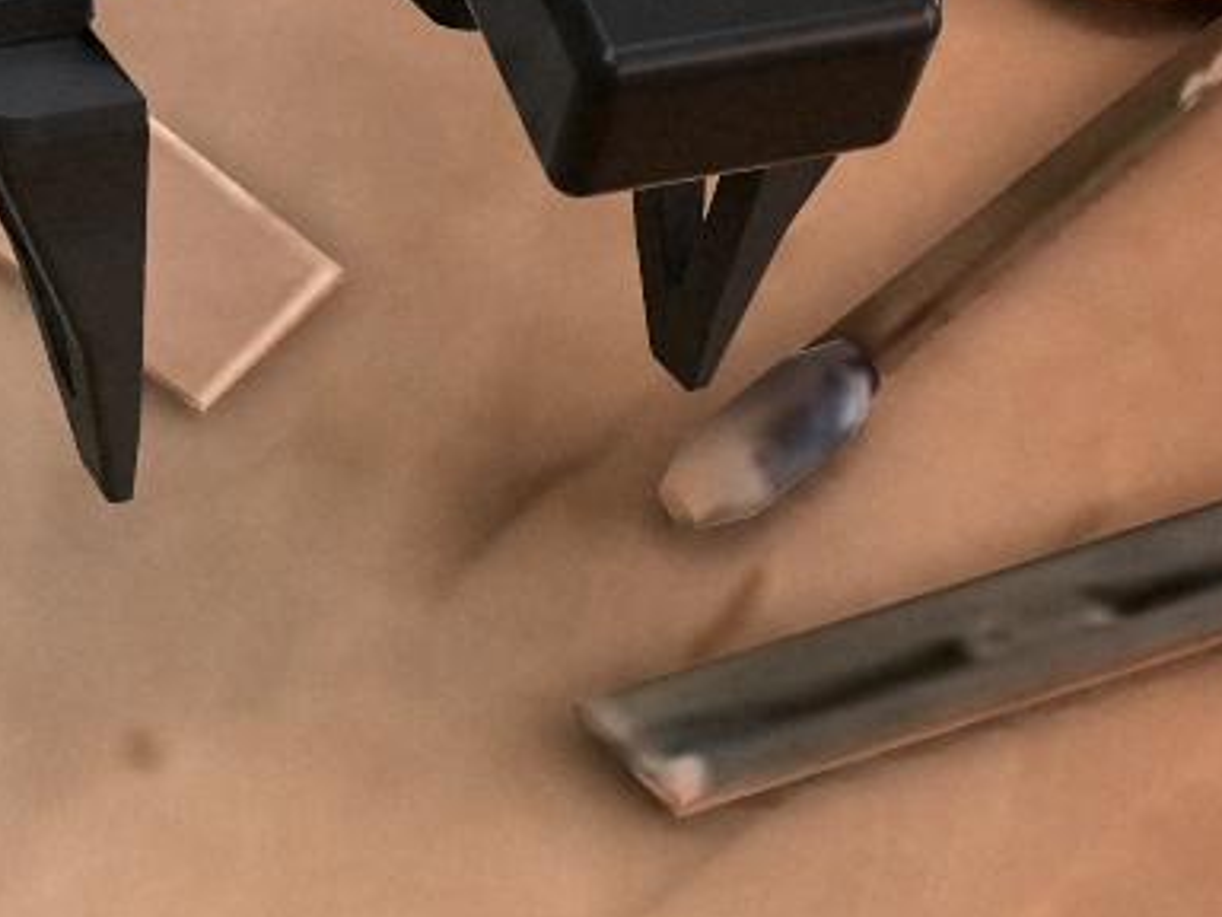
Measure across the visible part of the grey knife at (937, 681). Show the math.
True size: about 2.2 cm
Edges: (911, 598), (952, 728)
Apparent size = sqrt((952 - 911)^2 + (728 - 598)^2) = 136 px
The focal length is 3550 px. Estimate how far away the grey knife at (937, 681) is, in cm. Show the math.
Depth = focal length * true size / apparent size = 3550 * 2.2 / 136 = 57.4 cm
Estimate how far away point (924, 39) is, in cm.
37.2
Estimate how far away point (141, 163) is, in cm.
43.8
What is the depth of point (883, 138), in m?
0.39
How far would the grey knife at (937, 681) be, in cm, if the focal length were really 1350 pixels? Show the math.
Depth = focal length * true size / apparent size = 1350 * 2.2 / 136 = 21.8 cm
